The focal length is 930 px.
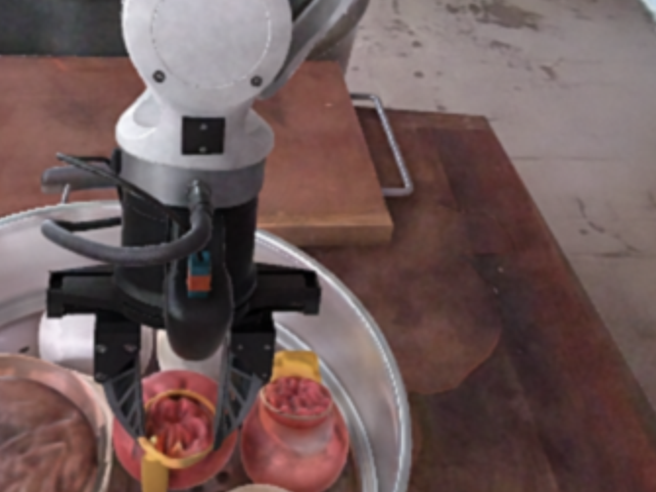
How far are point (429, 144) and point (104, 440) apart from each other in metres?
0.476

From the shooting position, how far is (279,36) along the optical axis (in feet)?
1.329

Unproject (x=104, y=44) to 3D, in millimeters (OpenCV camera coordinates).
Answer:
(-235, -212, 953)

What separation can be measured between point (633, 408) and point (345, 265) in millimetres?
248

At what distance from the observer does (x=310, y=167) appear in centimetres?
85.2

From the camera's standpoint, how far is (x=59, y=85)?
899mm

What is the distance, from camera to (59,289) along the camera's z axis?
0.501m

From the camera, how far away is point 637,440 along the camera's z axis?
702 millimetres

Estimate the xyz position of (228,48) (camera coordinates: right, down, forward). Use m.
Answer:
(-0.044, -0.087, 0.401)

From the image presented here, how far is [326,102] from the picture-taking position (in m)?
0.935

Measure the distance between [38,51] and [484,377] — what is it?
22.28 inches

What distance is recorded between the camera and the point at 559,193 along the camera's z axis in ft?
7.415

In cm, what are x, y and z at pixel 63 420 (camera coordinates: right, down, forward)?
(-16.9, 10.9, 60.7)

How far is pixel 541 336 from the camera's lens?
0.766 metres

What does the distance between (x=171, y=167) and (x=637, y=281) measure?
1.784m

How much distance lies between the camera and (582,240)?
2.138m
